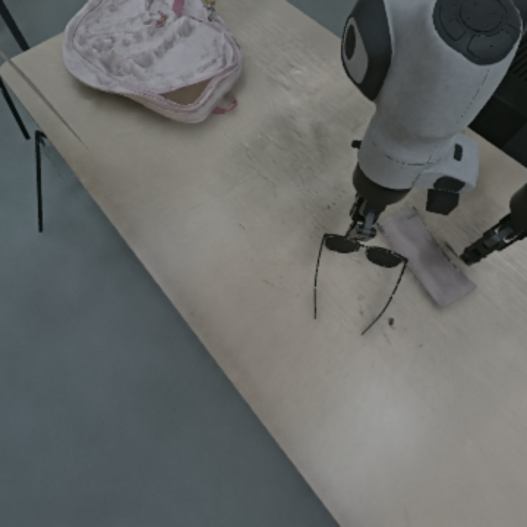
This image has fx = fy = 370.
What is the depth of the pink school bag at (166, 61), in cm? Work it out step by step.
Actual size ≈ 41.2 cm
Endpoints: (63, 61), (244, 61)
Size in the image = 244 − 63 = 181 px
Depth = focal length × actual size ÷ size in the image = 370 × 41.2 ÷ 181 = 84.2 cm
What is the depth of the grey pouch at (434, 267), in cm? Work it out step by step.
Actual size ≈ 18.7 cm
Endpoints: (392, 213), (458, 298)
Size in the image = √((458 − 392)² + (298 − 213)²) = 108 px
Depth = focal length × actual size ÷ size in the image = 370 × 18.7 ÷ 108 = 64.1 cm
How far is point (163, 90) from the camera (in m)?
0.757
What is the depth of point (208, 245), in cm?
71.8
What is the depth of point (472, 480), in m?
0.552
